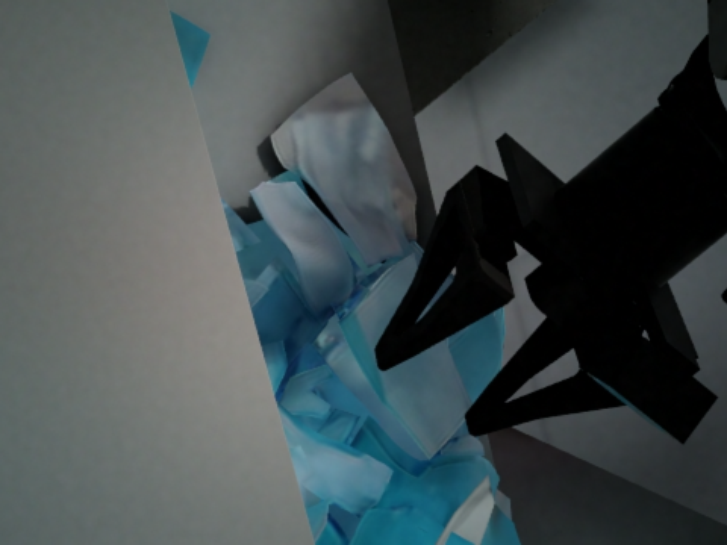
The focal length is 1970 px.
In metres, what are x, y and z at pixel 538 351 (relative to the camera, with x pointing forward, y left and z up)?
(0.854, -0.076, -0.034)

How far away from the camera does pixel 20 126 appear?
1.536ft

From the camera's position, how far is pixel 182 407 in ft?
1.67

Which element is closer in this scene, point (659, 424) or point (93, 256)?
point (93, 256)

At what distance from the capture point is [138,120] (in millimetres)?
484

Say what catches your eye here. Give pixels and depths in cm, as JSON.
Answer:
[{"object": "pale blue offcut", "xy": [350, 146], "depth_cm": 94.0}]

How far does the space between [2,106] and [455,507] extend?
18.98 inches

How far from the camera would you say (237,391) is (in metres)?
0.52

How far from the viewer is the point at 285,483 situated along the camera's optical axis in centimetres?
53.0

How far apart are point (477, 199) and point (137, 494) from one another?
321 mm

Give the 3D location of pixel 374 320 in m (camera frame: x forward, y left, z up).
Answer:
(0.882, -0.005, -0.021)

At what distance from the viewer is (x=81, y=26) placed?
1.545ft

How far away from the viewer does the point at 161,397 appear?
1.654ft

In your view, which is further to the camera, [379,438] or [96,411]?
[379,438]

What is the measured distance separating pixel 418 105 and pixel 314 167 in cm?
62.5

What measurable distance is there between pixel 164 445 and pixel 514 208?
1.099 feet

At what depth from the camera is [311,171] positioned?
3.032 ft

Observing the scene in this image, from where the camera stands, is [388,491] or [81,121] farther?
[388,491]
